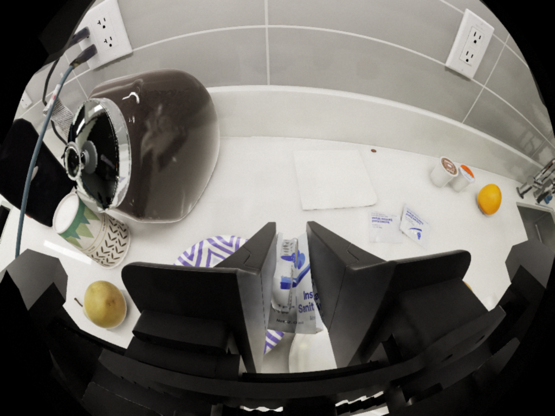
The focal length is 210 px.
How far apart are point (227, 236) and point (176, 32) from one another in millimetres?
310

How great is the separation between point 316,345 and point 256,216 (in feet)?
0.630

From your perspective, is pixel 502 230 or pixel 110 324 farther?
pixel 502 230

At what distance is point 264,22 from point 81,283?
501mm

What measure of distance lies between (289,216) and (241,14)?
0.300m

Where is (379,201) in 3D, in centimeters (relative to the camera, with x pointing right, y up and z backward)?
(16.4, 1.0, -30.8)

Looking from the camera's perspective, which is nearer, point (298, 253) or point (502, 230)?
point (298, 253)

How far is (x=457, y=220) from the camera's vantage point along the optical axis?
0.951 feet

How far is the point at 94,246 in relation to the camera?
0.204 m

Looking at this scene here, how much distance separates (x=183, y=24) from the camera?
194 millimetres

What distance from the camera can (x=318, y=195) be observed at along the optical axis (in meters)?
0.311

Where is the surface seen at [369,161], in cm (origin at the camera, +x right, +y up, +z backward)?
(16.9, 8.5, -35.0)

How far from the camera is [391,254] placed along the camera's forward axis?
0.869 feet

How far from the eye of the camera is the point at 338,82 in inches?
11.00

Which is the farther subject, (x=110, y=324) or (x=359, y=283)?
(x=110, y=324)

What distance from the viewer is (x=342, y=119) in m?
0.327

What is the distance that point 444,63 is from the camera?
0.198m
